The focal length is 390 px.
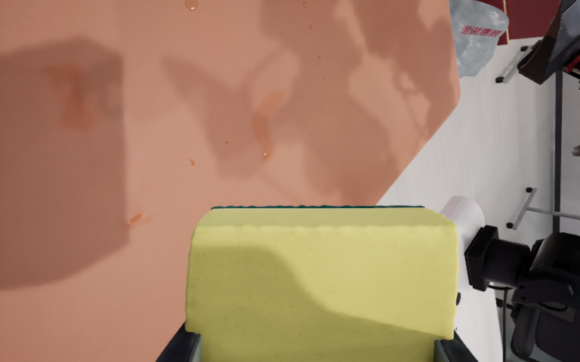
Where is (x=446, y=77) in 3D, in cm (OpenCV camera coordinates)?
(20.7, -13.7, 51.7)

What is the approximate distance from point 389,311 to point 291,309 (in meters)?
0.026

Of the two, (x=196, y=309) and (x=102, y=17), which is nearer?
(x=196, y=309)

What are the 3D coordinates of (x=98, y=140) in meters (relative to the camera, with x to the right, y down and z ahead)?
(-0.109, -0.023, 0.222)

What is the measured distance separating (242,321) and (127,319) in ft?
0.594

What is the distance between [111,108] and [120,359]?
15.9 centimetres

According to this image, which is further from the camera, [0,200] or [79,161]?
[79,161]

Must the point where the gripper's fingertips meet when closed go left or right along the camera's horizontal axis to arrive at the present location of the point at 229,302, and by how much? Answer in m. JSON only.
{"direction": "left", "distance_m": 0.024}

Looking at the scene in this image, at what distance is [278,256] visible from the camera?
0.333ft

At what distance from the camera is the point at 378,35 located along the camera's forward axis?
0.396 metres

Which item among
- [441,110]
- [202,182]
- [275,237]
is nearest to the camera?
[275,237]

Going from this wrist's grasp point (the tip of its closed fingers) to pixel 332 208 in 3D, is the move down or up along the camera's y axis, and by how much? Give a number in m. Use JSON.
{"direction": "up", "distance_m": 0.031}

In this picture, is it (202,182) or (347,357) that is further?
(202,182)

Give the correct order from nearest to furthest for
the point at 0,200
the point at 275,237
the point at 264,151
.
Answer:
the point at 275,237, the point at 0,200, the point at 264,151

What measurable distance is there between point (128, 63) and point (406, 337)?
207 millimetres

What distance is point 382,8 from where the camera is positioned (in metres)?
0.394

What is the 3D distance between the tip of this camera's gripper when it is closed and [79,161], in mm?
164

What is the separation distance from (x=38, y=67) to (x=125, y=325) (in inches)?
6.34

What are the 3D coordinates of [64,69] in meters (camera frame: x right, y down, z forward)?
(-0.118, -0.059, 0.205)

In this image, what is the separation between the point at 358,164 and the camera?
1.328ft

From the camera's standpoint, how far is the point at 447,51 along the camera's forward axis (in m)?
0.507

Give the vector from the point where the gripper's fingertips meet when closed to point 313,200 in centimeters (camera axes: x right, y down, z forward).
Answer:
(1.5, -2.1, 24.0)

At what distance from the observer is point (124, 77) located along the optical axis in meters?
0.227

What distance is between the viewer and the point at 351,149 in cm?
39.3

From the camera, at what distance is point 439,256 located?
0.103 meters

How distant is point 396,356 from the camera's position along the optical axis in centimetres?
10.6

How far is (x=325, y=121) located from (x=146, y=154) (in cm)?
17.2
